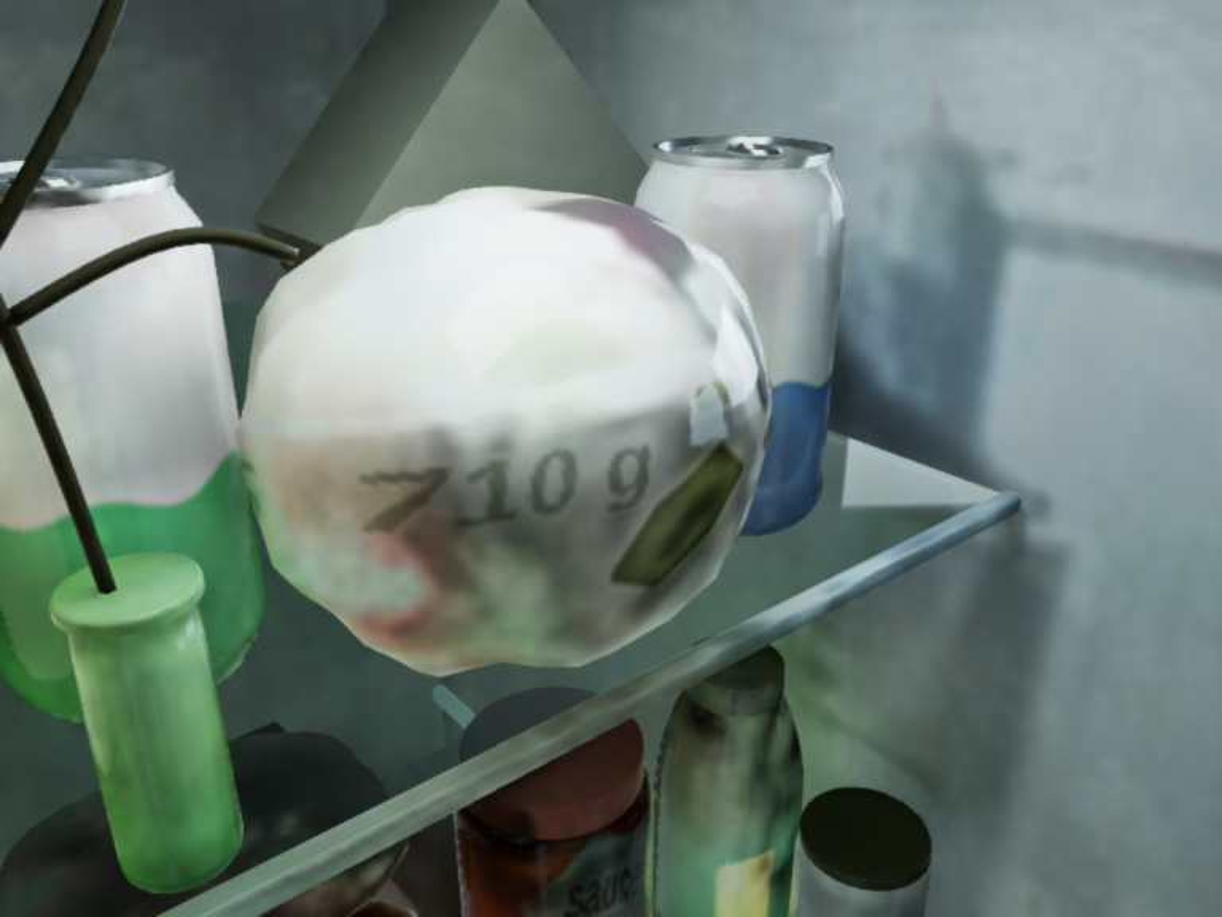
(1) Planning a pinch grasp on the white round pack at pixel [530, 494]: how wide is it?
[1] 5 in [2] 2 in [3] 3 in [4] 7 in
Solution: [1] 5 in
(2) Work out how far the white round pack at pixel [530, 494] is from the camera's viewpoint.
[1] 5 in [2] 3 in [3] 8 in [4] 13 in
Solution: [3] 8 in
